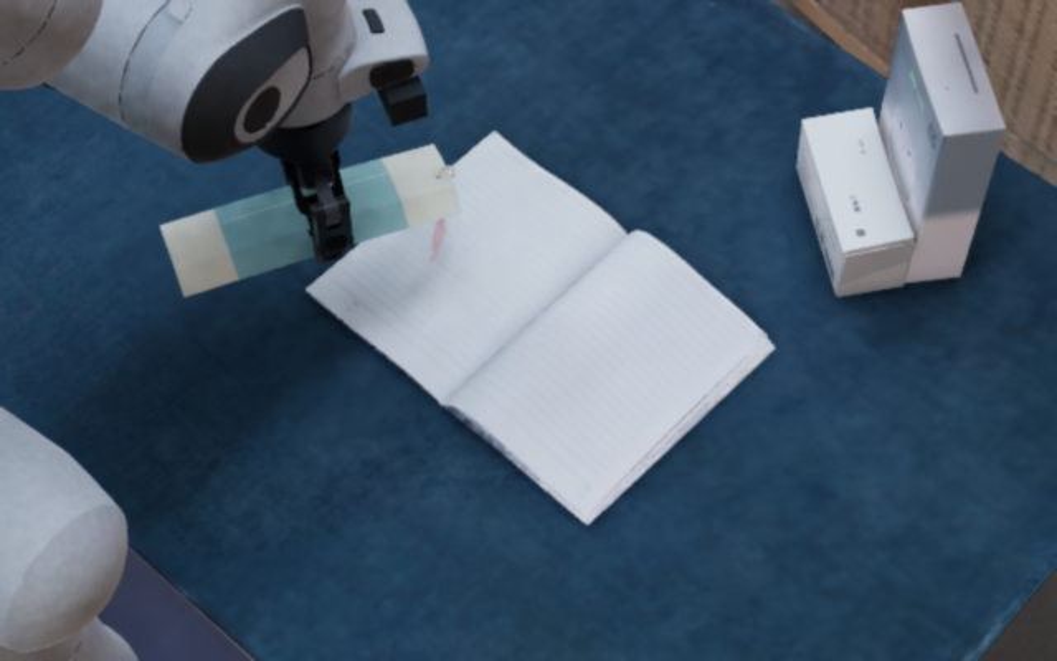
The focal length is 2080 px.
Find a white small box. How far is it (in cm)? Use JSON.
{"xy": [864, 245], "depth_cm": 156.3}
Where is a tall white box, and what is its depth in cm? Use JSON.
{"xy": [940, 81], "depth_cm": 148.8}
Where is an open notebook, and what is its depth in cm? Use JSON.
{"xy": [590, 397], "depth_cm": 155.1}
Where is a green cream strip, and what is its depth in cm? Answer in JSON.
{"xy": [270, 215], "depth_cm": 151.0}
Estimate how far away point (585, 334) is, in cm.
157.2
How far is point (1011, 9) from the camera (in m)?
2.278
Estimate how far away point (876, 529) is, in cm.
150.7
